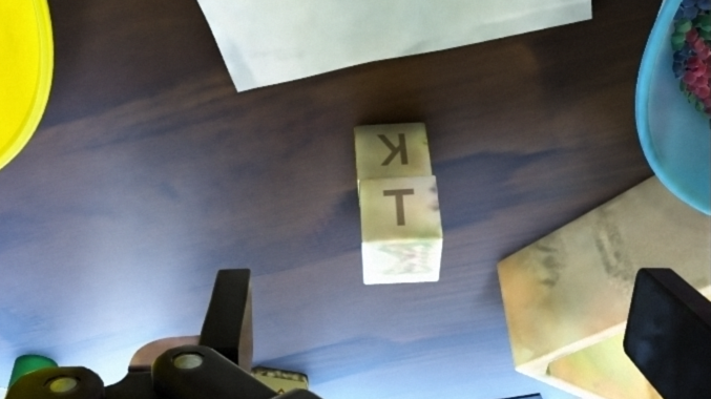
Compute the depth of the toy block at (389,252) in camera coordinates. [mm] I'd say 267 millimeters.
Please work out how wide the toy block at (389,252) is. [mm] I'd say 30 millimeters.
